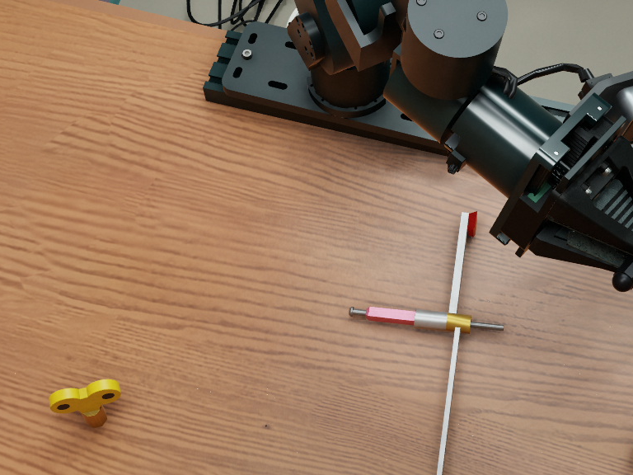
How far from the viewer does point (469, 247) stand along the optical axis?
3.599ft

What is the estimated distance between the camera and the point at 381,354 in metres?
1.059

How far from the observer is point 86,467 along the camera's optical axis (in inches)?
40.64

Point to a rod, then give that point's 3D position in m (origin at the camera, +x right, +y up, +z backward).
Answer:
[451,318], at (0.098, -0.059, -1.054)

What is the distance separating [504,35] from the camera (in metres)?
2.103

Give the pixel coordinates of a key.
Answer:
(105, 394)

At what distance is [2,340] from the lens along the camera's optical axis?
1087 mm

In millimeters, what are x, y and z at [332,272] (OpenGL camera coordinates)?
(12, -27, -1095)

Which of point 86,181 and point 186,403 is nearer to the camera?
point 186,403

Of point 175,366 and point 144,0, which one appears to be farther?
point 144,0

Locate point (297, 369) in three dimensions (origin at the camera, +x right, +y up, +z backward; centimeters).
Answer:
(-1.4, -9.7, -105.8)

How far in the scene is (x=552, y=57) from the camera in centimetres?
207.8

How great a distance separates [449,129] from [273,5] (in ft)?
4.270

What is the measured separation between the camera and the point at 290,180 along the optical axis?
1138 millimetres

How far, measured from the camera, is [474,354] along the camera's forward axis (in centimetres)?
105.4

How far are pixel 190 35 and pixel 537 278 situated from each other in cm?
36.2

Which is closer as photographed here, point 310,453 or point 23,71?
point 310,453

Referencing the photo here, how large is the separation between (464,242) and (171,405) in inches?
9.81

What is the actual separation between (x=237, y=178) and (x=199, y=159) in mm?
37
